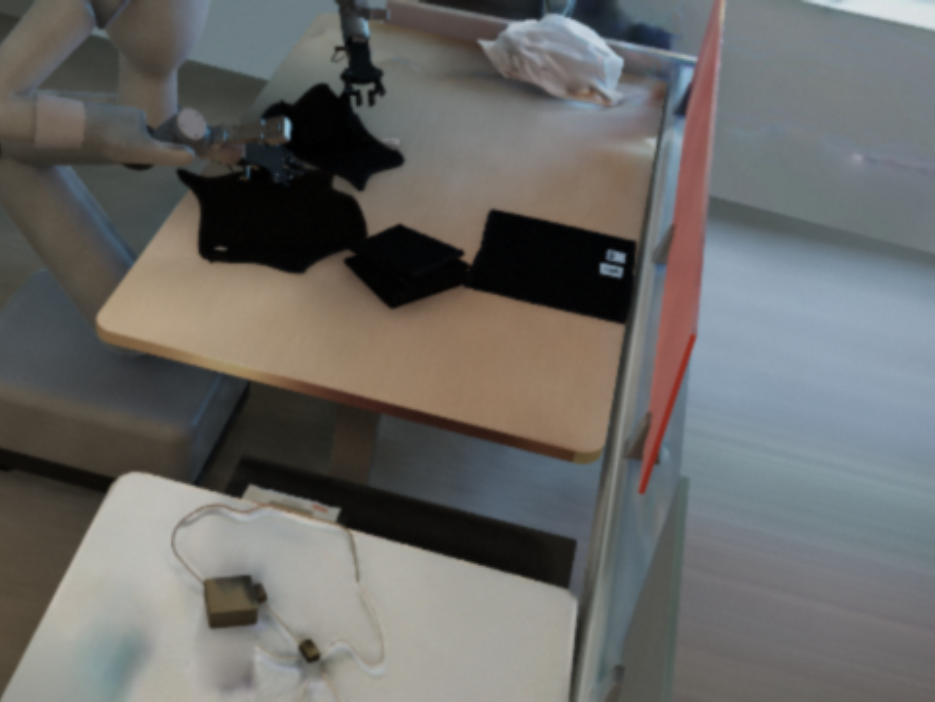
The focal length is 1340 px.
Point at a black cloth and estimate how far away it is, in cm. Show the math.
Position in the image: (548, 262)
Edge pixels: (479, 248), (633, 283)
Apparent size = √((633 - 479)² + (283 - 248)²) = 158 px
Real size ≈ 31.0 cm
Depth = focal length × real size / apparent size = 1340 × 31.0 / 158 = 262.9 cm
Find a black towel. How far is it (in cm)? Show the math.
Position in the image: (337, 121)
Edge pixels: (307, 90), (343, 151)
Apparent size = √((343 - 307)² + (151 - 90)²) = 71 px
Real size ≈ 14.8 cm
Depth = focal length × real size / apparent size = 1340 × 14.8 / 71 = 279.3 cm
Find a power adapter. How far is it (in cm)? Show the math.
Position in the image: (226, 607)
Edge pixels: (233, 577), (237, 625)
Apparent size = √((237 - 233)² + (625 - 577)²) = 48 px
Real size ≈ 6.7 cm
Depth = focal length × real size / apparent size = 1340 × 6.7 / 48 = 187.0 cm
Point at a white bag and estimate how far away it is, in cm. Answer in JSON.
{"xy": [560, 41], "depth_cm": 325.3}
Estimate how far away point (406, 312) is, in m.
2.48
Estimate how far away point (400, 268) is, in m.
2.46
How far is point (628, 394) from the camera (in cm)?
229.9
